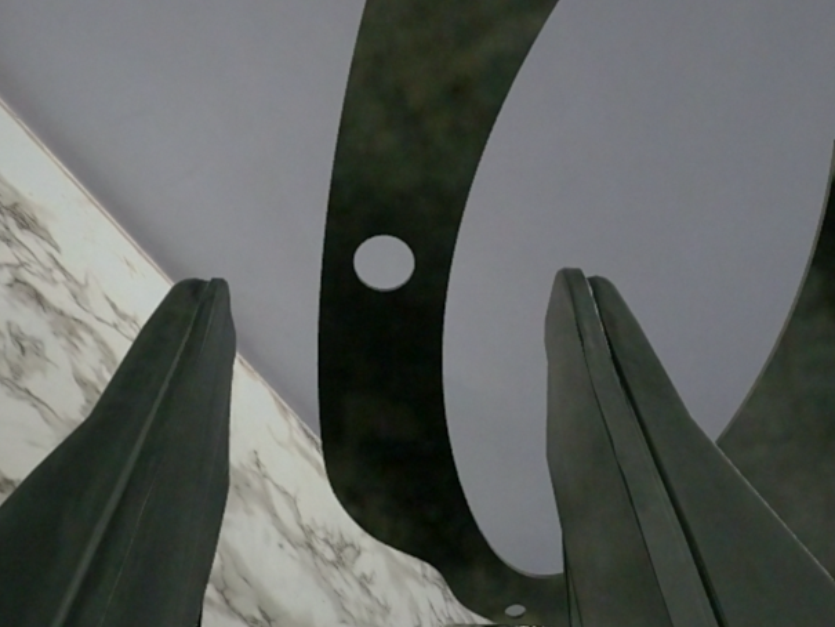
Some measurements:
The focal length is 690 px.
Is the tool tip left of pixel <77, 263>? Nope
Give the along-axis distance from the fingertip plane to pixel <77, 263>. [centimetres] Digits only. 28
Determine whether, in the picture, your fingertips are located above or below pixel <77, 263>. Below
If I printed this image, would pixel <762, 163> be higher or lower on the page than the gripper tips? Higher
